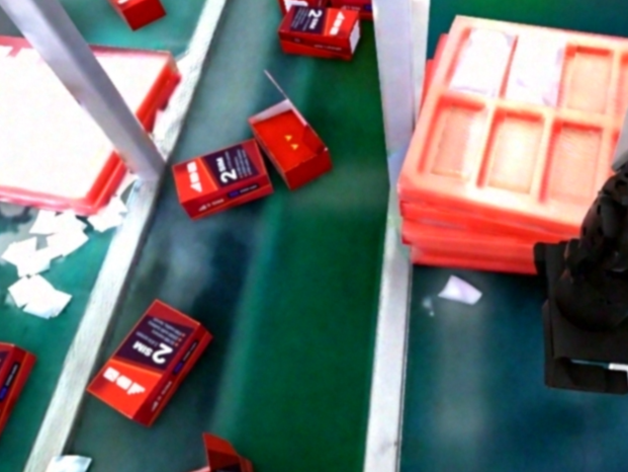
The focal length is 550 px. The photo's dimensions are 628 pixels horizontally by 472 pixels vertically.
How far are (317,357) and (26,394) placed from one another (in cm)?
40.9

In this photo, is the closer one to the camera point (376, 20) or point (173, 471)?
point (376, 20)

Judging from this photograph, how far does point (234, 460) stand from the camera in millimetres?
657

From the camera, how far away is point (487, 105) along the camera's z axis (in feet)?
2.339

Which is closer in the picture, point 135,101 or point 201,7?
point 135,101

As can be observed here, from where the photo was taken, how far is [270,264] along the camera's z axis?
861 millimetres

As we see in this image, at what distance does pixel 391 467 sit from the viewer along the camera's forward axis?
0.673 meters

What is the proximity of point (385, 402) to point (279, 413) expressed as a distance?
14.3cm

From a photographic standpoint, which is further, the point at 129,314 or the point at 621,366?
the point at 129,314

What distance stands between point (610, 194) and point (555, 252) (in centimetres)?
14.0

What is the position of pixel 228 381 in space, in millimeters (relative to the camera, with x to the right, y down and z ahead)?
(-115, 201, 780)

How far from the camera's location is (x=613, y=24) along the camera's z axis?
97.6cm

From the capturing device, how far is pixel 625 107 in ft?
2.255

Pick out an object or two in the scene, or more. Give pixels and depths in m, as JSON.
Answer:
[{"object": "red tray", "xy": [511, 163], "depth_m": 0.677}, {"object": "shut red box", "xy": [161, 343], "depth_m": 0.769}]

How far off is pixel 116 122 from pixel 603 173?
68.7 cm

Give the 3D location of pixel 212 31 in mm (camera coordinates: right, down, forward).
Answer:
(-207, -427, 1161)

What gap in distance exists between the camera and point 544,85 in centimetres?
71.1

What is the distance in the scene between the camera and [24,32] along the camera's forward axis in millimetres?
718
